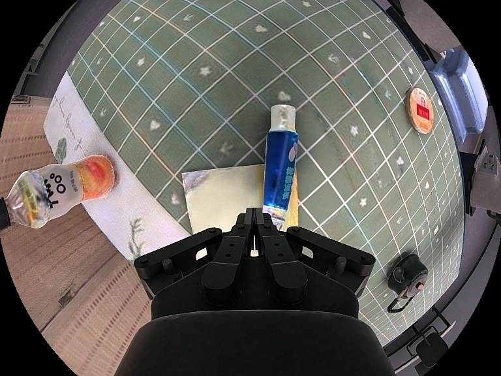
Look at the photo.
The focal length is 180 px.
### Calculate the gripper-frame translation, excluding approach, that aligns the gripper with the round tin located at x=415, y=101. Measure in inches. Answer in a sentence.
In the plane perpendicular to the gripper's axis, the tool must move to align with the round tin located at x=415, y=101 by 10.5 inches to the right and 6.3 inches up.

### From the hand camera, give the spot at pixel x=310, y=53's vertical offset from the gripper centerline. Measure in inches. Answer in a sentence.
The up/down move of the end effector in its own frame that lines it up with the spot at pixel x=310, y=53 is 7.8 inches up.

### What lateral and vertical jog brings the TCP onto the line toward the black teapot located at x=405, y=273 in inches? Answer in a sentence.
Lining up the fingers on the black teapot located at x=405, y=273 means moving them 11.7 inches to the right and 5.9 inches down.

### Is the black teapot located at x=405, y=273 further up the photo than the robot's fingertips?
No.

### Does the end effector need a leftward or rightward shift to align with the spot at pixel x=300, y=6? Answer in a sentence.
Aligning the TCP with the spot at pixel x=300, y=6 requires a shift to the right.

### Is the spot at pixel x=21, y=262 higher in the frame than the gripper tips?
No.

